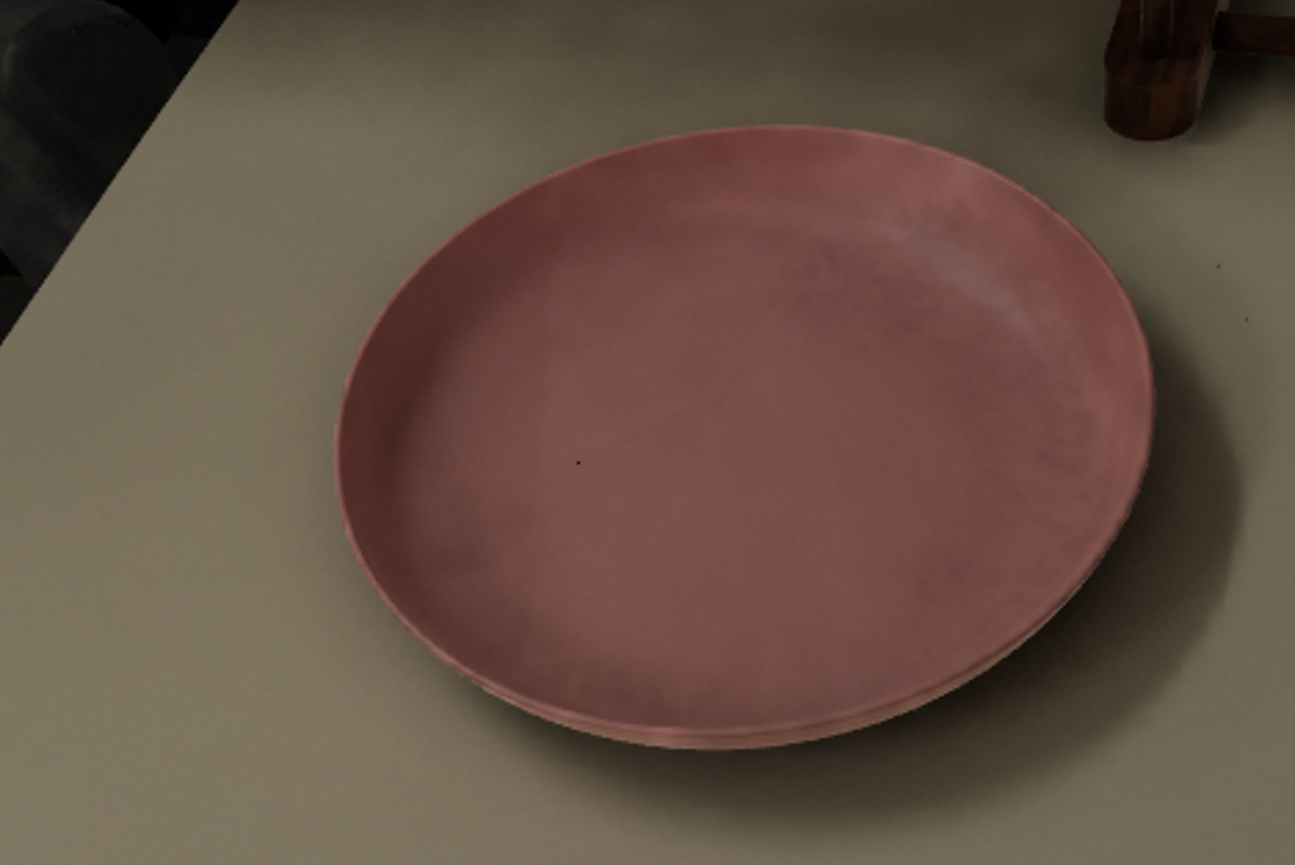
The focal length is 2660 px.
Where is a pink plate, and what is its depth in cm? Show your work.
Location: (882, 324)
Edges: (334, 436), (1153, 436)
Size in the image = 1153 - 334 = 819 px
True size ≈ 19.2 cm
Distance from the camera = focal length · true size / size in the image = 2660 · 19.2 / 819 = 62.4 cm
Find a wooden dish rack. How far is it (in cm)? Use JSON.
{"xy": [1166, 53], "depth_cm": 68.2}
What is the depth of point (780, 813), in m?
0.581
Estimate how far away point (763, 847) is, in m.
0.576
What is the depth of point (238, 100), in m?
0.755
